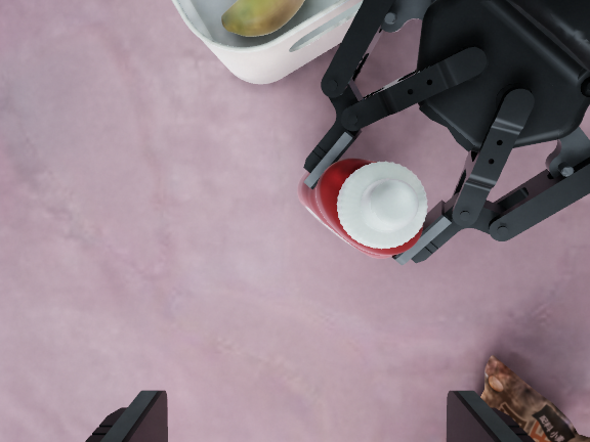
Operator: Say the depth of the spot at pixel (15, 273).
(a) 22 inches (b) 35 inches (c) 9 inches (d) 14 inches
Robot: (d)
Operator: how far away is the spot at pixel (409, 325) from the camera in this shot
(a) 8 inches (b) 14 inches (c) 24 inches
Robot: (b)
Operator: What distance separates the spot at pixel (121, 282) from the camera?
(a) 8 inches (b) 14 inches (c) 25 inches
Robot: (b)
Operator: Say the depth of the spot at pixel (388, 413).
(a) 8 inches (b) 14 inches (c) 4 inches
Robot: (b)
Operator: The spot at pixel (277, 142) is how far from the camera?
(a) 7 inches (b) 14 inches
Robot: (b)
Operator: Give me the depth of the spot at pixel (11, 360).
(a) 14 inches (b) 31 inches
Robot: (a)
Operator: Next, the distance between the spot at pixel (11, 360) and the spot at pixel (277, 142).
(a) 34 inches (b) 11 inches (c) 19 inches
Robot: (b)
